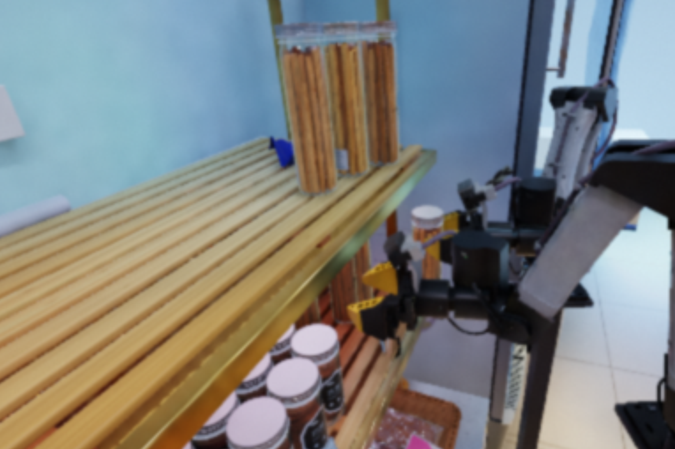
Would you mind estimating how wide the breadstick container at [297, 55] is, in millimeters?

51

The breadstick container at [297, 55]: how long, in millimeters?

186

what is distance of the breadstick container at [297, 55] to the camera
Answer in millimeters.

457

